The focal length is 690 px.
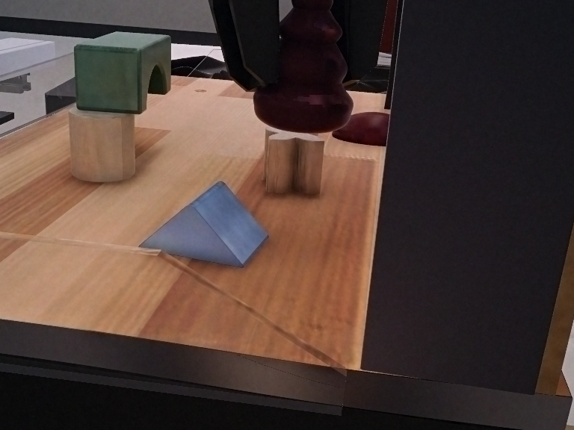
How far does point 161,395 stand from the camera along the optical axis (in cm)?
19.6

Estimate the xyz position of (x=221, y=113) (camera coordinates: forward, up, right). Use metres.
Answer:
(0.452, 0.067, -0.043)

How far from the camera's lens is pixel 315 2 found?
216 millimetres

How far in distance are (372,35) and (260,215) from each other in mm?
90

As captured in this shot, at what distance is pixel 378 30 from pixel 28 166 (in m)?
0.183

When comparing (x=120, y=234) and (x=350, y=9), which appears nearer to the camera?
(x=350, y=9)

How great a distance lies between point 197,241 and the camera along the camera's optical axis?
9.34 inches

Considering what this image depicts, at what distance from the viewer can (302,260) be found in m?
0.245

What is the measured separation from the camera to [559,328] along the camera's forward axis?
6.75 inches

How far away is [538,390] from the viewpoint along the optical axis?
17.8 centimetres

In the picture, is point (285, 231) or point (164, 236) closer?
point (164, 236)

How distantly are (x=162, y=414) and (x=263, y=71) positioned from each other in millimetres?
108

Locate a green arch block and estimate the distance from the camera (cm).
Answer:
[124, 72], 29.9 cm

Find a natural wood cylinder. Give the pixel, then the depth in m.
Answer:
[100, 137], 0.301 m

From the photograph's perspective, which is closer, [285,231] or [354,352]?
[354,352]

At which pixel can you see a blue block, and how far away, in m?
(192,235), 0.237 m

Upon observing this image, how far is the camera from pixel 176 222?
0.778ft

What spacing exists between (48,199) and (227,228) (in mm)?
90

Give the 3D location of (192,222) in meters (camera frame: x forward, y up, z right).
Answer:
(0.235, -0.002, -0.032)

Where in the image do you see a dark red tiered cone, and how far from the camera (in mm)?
(319,62), 218 mm

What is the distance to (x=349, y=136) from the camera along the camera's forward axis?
0.401 m
